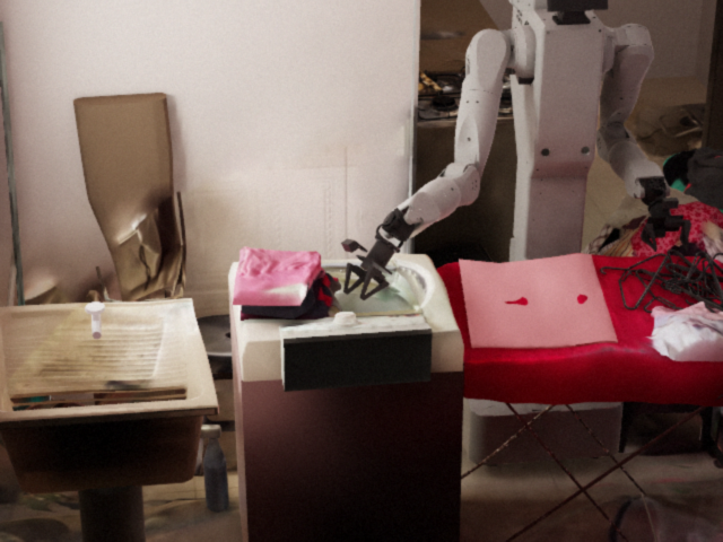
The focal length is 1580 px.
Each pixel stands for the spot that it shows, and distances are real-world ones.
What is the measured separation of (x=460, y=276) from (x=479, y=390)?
0.46 metres

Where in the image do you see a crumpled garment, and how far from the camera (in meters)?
(705, 328), 4.192 meters

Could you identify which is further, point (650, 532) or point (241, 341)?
point (650, 532)

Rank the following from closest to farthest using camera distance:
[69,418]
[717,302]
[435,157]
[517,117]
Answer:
[69,418] < [717,302] < [517,117] < [435,157]

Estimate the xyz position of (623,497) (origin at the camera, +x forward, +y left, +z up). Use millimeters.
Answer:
(5032, -833, -722)

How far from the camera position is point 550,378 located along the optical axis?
13.857 feet

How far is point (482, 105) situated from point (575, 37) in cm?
32.4

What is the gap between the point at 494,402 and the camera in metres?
5.06

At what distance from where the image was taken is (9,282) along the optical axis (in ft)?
16.50

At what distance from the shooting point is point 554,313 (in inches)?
172.54

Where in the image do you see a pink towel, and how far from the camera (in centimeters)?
(551,281), 453.6 centimeters

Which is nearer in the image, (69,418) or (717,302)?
(69,418)

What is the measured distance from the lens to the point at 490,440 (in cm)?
504.0

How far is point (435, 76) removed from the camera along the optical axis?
585.8cm

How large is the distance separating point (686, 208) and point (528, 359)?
3.421 ft

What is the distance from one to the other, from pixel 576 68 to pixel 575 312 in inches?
28.18

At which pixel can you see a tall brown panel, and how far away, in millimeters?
(111, 125), 4952 millimeters

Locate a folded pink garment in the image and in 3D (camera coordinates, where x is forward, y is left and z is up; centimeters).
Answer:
(266, 282), at (408.7, 24.7, -3.1)

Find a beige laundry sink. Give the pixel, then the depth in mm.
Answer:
(112, 512), 4155 mm

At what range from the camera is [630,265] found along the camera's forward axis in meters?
4.64

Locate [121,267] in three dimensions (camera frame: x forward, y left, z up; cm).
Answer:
(513.7, 78.1, 1.3)

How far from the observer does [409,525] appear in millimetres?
4356

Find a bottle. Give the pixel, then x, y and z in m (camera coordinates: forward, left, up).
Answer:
(217,469), at (4.861, 0.443, -0.610)
